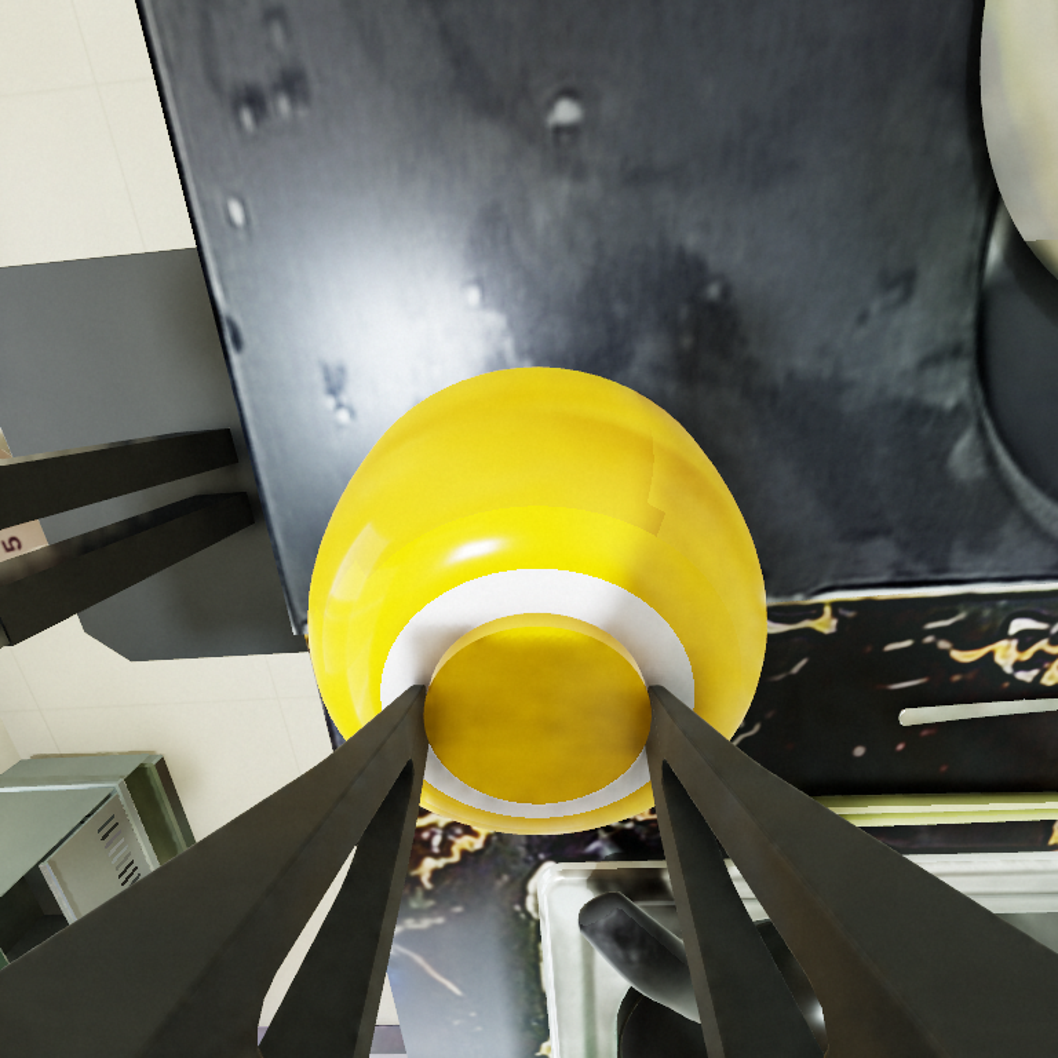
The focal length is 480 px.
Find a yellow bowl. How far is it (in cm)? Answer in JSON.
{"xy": [566, 539], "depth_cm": 9.1}
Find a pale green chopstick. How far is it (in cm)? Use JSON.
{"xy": [973, 802], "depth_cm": 19.4}
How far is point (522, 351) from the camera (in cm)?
15.3
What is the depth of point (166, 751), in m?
1.189
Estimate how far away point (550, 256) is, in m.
0.144
